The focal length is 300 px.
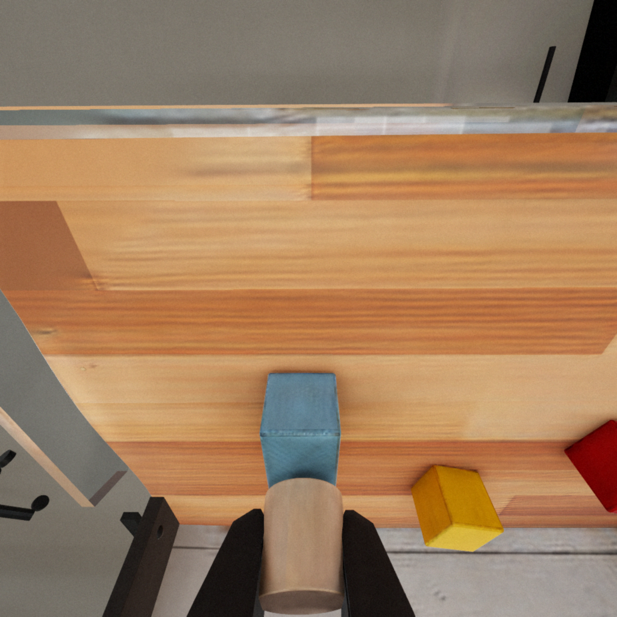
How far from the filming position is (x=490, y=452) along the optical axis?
163 millimetres

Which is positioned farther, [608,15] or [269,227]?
[608,15]

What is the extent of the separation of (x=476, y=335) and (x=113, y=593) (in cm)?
21.6

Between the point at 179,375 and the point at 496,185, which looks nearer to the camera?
the point at 496,185

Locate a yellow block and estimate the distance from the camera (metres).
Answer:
(472, 513), 0.151 metres

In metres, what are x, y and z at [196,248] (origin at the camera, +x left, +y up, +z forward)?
(0.036, 0.019, 0.096)

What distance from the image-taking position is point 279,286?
4.10 inches

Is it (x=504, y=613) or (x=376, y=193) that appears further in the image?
(x=504, y=613)

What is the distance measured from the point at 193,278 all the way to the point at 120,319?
3.5 cm

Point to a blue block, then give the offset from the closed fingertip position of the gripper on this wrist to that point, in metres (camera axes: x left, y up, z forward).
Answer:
(314, 437), offset (-0.004, 0.038, -0.005)

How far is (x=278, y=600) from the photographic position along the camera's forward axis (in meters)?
0.087

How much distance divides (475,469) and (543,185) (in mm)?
156

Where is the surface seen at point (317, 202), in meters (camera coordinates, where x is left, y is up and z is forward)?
(-0.003, 0.031, 0.088)

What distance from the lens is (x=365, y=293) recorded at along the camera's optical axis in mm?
106

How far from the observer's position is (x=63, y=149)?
3.17 inches

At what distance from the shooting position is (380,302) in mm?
108

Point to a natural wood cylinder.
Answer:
(298, 563)

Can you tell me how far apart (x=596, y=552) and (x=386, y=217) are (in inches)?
11.15

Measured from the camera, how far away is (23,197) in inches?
3.45

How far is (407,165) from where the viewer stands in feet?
0.271
